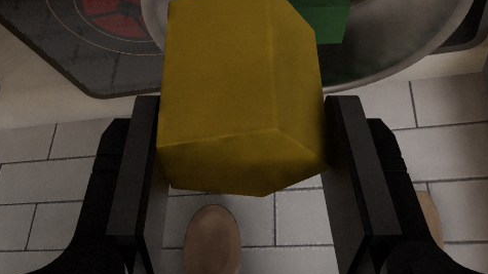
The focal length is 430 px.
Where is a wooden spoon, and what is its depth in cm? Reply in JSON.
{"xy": [205, 248], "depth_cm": 26.6}
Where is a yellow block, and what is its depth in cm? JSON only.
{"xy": [269, 107], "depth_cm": 8.4}
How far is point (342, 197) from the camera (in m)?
0.090
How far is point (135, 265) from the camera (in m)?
0.076
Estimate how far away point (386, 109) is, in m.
0.305
